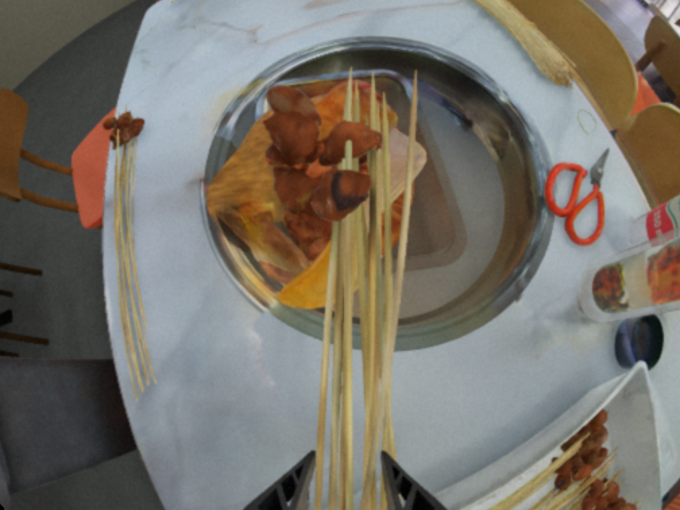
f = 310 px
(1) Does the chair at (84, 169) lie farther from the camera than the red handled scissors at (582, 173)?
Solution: yes
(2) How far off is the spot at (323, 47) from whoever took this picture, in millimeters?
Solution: 341
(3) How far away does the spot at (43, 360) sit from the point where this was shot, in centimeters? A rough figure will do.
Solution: 19
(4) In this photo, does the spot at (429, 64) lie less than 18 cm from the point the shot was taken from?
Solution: no
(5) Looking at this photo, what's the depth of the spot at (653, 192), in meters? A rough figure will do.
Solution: 0.37
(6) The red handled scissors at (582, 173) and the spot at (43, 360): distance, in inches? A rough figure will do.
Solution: 24
